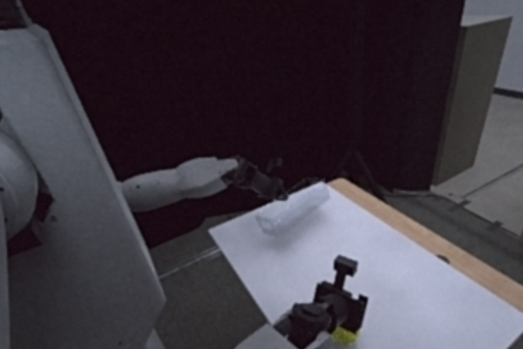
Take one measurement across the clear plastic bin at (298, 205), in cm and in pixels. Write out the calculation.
Real span ~ 26.3 cm
Edge pixels: (261, 231), (326, 184)
Span in the image = sqrt((326 - 261)**2 + (231 - 184)**2) = 80 px
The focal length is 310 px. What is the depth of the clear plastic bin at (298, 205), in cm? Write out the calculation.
Distance = focal length * real span / span in the image = 310 * 26.3 / 80 = 101.9 cm
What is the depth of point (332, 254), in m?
0.94
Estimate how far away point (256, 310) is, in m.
1.58
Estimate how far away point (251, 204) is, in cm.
228.7
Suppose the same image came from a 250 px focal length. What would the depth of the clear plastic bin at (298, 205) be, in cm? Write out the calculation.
Distance = focal length * real span / span in the image = 250 * 26.3 / 80 = 82.2 cm
